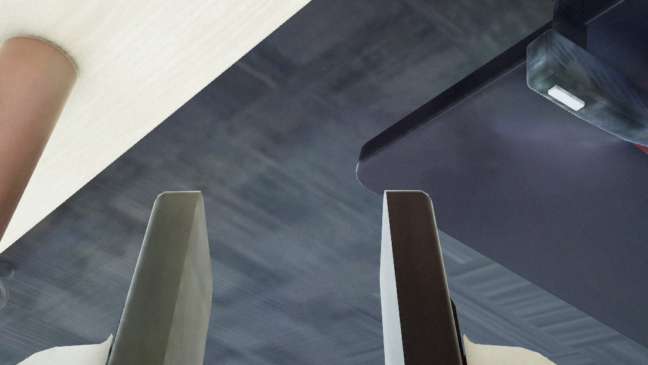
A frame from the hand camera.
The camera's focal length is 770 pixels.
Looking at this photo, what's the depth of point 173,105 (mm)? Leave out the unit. 489
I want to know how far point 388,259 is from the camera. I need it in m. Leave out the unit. 0.102
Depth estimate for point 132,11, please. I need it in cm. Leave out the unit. 42.3
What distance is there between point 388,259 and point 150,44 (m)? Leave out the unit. 0.368
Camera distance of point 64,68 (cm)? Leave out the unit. 45.9
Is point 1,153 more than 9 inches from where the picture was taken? yes
